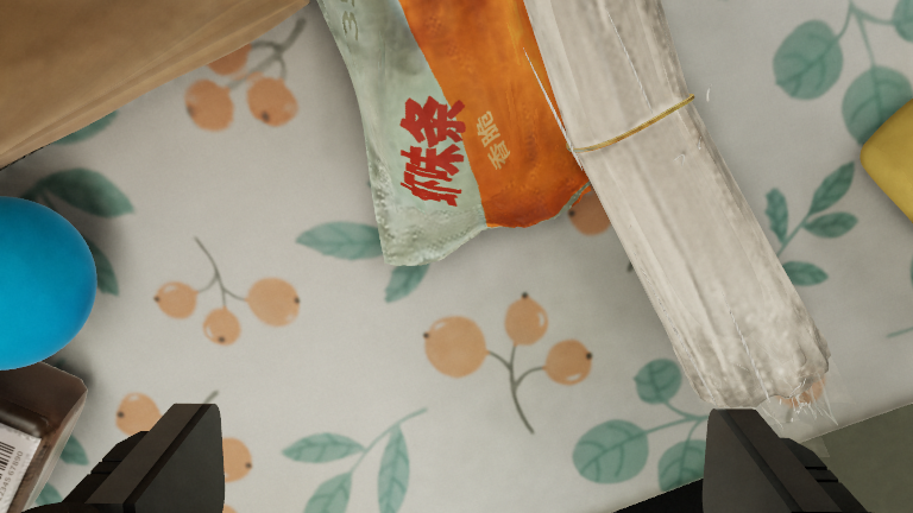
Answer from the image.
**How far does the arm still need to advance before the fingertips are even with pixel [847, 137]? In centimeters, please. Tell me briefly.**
20.8 centimetres in the pointing direction.

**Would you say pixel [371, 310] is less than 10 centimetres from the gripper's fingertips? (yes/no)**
No.

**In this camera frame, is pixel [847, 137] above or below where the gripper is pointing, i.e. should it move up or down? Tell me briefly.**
In the picture, up.

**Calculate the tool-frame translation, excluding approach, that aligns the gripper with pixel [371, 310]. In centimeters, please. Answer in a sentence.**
The gripper should go 4.0 centimetres to the left and 3.1 centimetres down.

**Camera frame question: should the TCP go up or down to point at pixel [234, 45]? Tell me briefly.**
Up, in the camera frame.

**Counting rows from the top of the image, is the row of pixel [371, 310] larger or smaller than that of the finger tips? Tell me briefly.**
The row number is smaller for pixel [371, 310].

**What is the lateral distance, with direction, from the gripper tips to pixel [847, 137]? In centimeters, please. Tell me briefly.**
15.7 centimetres to the right, more or less.

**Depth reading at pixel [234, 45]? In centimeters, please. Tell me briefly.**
Its depth is about 28.0 centimetres.

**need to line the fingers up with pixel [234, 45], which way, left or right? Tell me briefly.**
Left, I think.

